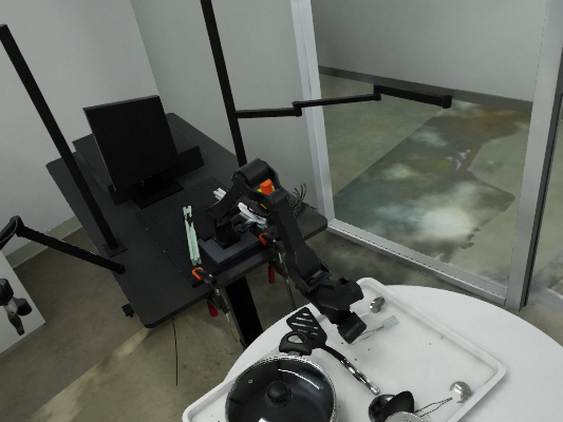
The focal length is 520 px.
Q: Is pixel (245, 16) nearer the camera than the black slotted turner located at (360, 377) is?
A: No
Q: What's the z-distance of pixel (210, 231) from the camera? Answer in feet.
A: 5.0
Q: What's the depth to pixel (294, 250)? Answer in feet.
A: 3.9
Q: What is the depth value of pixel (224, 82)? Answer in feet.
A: 5.1
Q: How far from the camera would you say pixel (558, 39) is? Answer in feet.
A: 5.1
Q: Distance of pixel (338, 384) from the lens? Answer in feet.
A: 4.2
